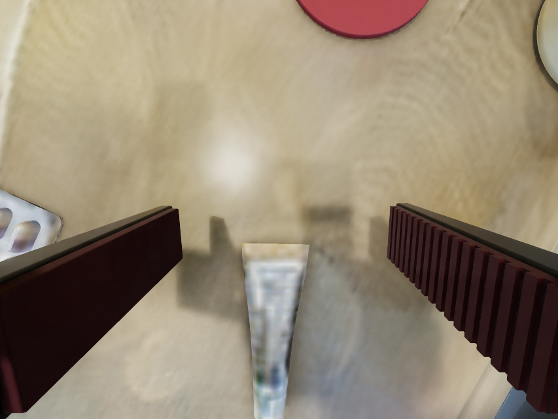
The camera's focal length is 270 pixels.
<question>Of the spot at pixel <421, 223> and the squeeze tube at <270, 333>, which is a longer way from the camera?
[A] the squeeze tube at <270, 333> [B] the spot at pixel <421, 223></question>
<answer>A</answer>
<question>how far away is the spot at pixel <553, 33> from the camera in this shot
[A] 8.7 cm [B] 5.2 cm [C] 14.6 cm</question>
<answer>C</answer>
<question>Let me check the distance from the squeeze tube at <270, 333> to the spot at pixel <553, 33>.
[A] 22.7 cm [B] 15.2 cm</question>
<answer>A</answer>
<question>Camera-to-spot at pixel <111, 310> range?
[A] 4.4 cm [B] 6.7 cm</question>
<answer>B</answer>
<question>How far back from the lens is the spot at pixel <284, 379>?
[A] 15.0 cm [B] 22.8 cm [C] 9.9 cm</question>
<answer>A</answer>
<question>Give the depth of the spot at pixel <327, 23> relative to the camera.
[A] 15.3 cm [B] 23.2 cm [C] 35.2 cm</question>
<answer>A</answer>
